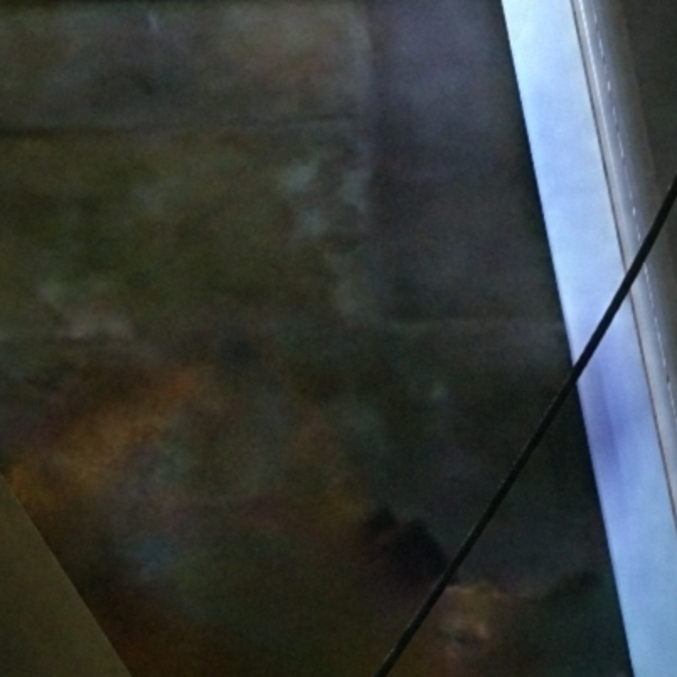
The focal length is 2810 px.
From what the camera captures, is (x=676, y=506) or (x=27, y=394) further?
(x=27, y=394)

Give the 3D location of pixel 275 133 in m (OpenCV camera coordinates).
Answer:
(-0.047, -0.151, 2.079)

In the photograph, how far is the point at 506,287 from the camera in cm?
207.6

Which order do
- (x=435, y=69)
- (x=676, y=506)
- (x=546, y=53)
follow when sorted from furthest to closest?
(x=435, y=69) → (x=546, y=53) → (x=676, y=506)

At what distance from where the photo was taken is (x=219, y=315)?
6.725 ft

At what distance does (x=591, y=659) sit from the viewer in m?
2.032

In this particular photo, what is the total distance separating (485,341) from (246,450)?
0.195m

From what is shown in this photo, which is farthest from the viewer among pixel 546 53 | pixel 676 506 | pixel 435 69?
pixel 435 69

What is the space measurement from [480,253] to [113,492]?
32.3 centimetres

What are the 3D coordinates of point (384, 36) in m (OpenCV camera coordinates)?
(0.035, -0.226, 2.102)

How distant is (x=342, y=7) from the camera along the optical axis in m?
2.103

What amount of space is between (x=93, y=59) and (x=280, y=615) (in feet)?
1.413

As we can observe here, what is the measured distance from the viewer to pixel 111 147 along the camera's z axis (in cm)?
206.5

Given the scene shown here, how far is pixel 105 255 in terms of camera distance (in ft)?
6.723

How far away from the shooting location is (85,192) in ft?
6.746

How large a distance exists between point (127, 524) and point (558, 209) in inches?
14.99

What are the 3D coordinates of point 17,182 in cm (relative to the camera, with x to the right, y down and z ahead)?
(-23.3, -11.3, 205.2)

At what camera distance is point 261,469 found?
2.032m

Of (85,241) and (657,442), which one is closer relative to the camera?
(657,442)

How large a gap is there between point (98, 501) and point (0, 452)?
0.255 ft

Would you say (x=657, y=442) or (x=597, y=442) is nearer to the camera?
(x=657, y=442)

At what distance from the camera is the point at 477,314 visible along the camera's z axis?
2.070 m

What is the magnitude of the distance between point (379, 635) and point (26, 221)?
0.394 metres
